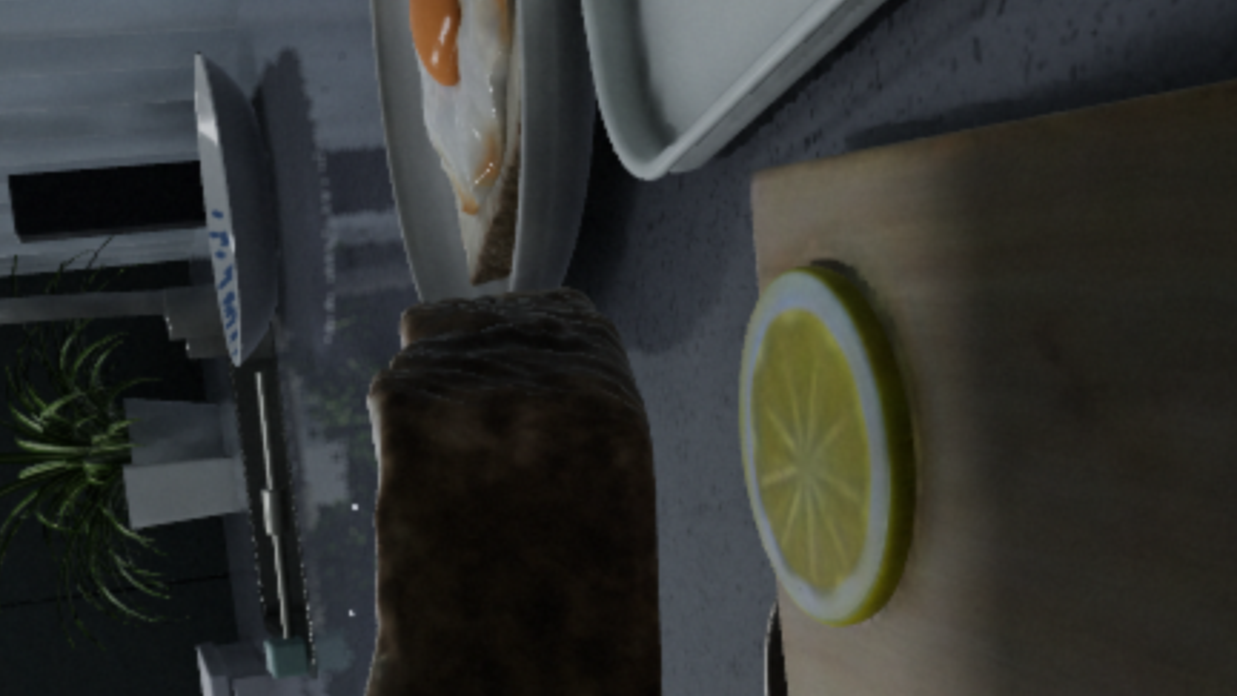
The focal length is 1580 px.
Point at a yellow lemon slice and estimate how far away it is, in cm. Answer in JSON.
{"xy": [800, 379], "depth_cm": 25.4}
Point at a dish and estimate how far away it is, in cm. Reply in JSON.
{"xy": [256, 279], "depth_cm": 119.8}
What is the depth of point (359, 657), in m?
1.056
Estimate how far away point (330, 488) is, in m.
1.084
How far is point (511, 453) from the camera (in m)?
0.099
